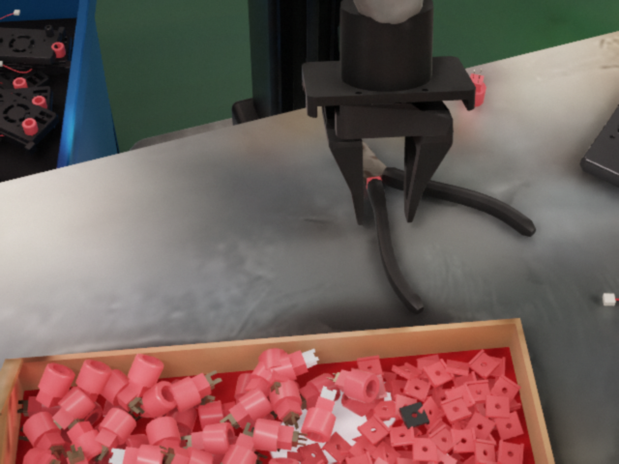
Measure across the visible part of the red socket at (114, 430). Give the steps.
True size ≈ 3.2 cm
Edge pixels: (94, 461), (126, 412)
Size in the image = sqrt((126 - 94)^2 + (461 - 412)^2) = 59 px
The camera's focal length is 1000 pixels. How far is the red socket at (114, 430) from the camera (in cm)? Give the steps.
Depth = focal length * true size / size in the image = 1000 * 3.2 / 59 = 54.2 cm
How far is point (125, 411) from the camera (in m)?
0.581
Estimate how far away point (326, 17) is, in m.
1.198
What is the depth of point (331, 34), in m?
1.217
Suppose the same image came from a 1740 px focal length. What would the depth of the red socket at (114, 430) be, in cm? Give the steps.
Depth = focal length * true size / size in the image = 1740 * 3.2 / 59 = 94.4 cm
